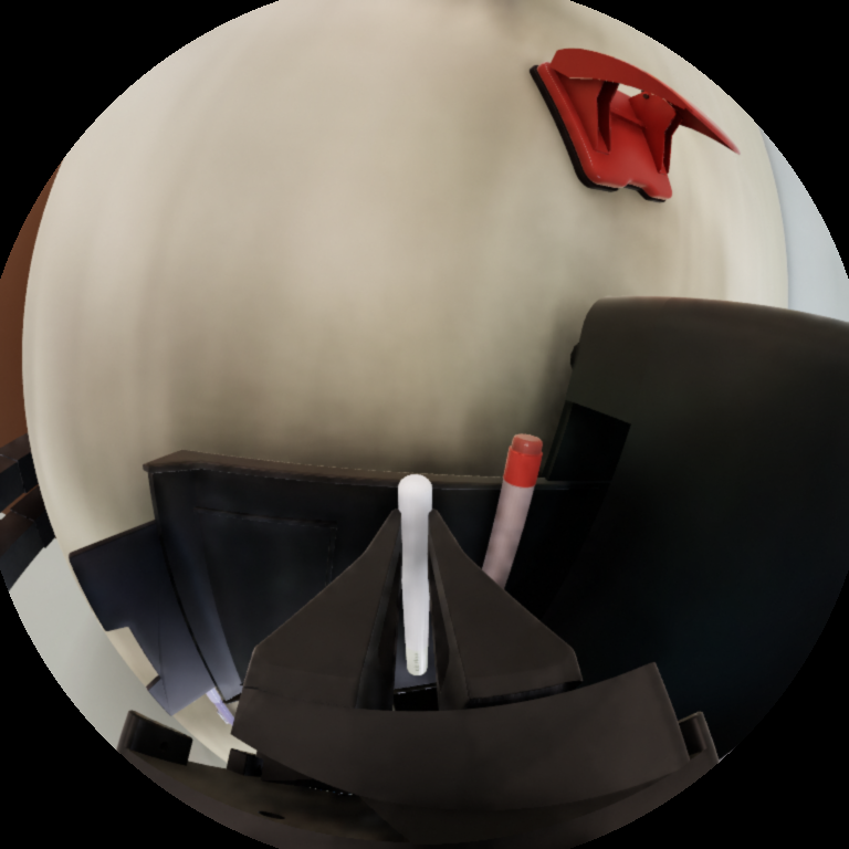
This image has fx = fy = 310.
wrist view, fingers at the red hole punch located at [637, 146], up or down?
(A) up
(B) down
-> (A) up
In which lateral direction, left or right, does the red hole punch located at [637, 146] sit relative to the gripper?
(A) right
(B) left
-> (A) right
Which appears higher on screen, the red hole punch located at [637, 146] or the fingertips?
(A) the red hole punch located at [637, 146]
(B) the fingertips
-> (A) the red hole punch located at [637, 146]
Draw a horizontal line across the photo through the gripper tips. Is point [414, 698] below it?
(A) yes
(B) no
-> (A) yes
